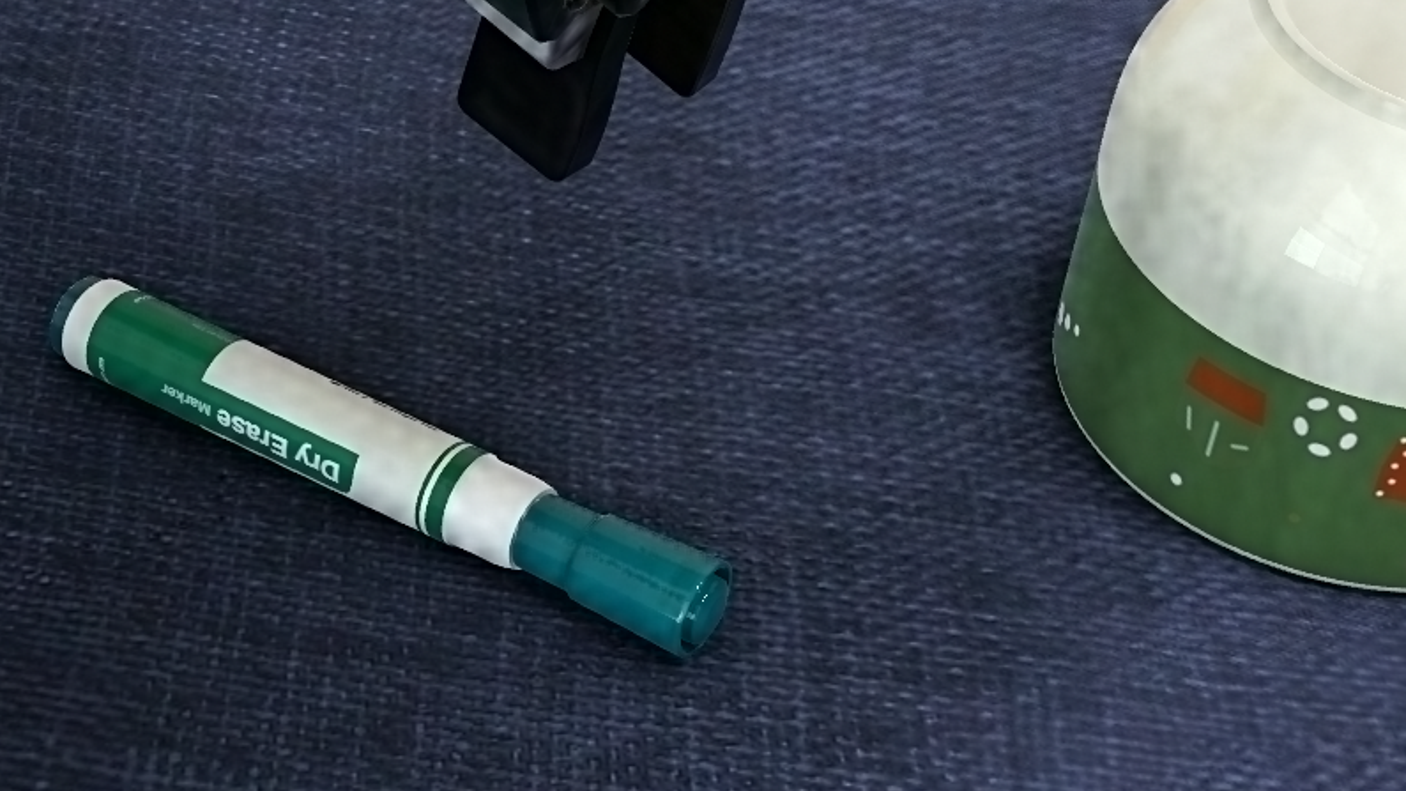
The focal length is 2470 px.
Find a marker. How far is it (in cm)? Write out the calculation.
Position in the image: (161, 361)
Edge pixels: (276, 463), (319, 373)
Apparent size = √((319 − 276)² + (463 − 373)²) = 100 px
Real size ≈ 1.7 cm
Depth = focal length × real size ÷ apparent size = 2470 × 1.7 ÷ 100 = 42.0 cm
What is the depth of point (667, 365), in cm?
47.7
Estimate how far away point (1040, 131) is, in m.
0.558
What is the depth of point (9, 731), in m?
0.387
